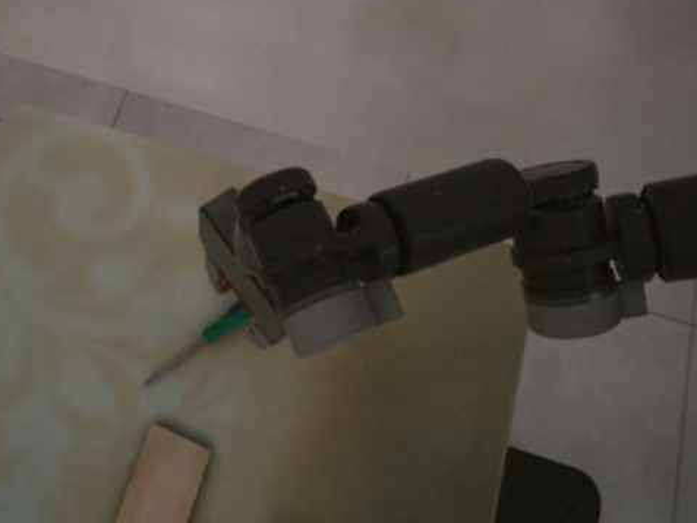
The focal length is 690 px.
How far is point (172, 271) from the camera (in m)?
0.946
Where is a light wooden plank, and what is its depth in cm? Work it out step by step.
Location: (150, 501)
Opposite edges: (133, 472), (196, 495)
Size in pixels = √((196 - 133)² + (495 - 472)²) = 67 px
True size ≈ 8.2 cm
Depth = focal length · true size / size in pixels = 690 · 8.2 / 67 = 84.4 cm
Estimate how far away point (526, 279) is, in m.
0.576
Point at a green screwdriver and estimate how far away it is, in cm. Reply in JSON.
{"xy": [239, 311], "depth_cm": 90.8}
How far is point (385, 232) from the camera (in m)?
0.472
